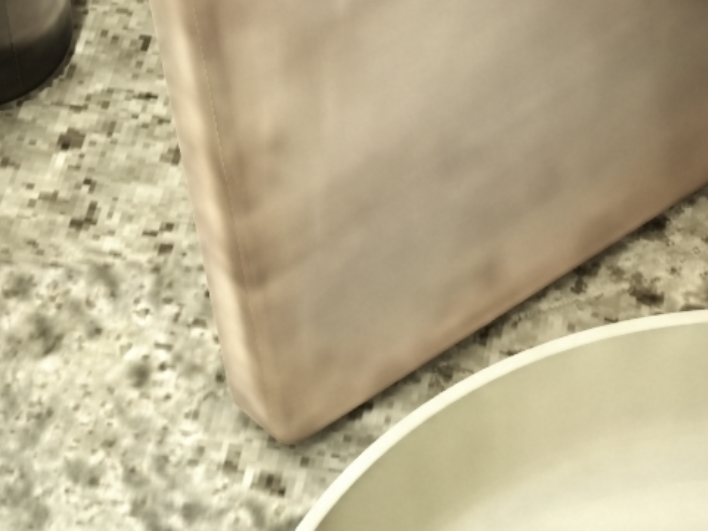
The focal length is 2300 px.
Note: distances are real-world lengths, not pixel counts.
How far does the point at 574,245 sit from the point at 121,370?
0.142 meters

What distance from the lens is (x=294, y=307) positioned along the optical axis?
0.631 m

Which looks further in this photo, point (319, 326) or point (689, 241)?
point (689, 241)

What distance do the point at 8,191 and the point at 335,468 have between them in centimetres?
15.0

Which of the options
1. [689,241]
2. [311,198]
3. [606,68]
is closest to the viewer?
[311,198]

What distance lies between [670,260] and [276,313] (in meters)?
0.149

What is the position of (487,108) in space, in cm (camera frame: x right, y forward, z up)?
(3.7, 64.2, 4.4)

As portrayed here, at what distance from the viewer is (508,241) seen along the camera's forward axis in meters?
0.676

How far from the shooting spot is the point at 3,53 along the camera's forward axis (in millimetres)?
737

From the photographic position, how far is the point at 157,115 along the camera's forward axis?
2.475 feet

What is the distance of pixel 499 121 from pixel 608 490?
0.357 ft

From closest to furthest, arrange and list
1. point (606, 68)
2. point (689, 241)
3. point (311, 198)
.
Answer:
point (311, 198) < point (606, 68) < point (689, 241)

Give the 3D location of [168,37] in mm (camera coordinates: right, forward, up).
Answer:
(-46, 577, 57)

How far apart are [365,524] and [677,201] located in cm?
17.8

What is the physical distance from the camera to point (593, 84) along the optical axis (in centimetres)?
66.7

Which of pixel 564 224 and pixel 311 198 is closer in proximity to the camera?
pixel 311 198

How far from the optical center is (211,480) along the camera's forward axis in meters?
0.660

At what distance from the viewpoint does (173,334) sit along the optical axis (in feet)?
2.279

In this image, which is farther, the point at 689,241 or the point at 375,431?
the point at 689,241

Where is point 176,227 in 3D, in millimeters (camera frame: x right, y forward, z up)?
(-56, 722, 12)

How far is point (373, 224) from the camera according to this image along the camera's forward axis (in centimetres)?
63.5

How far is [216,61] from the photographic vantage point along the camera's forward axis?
568mm

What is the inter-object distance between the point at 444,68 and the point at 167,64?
8.1 centimetres
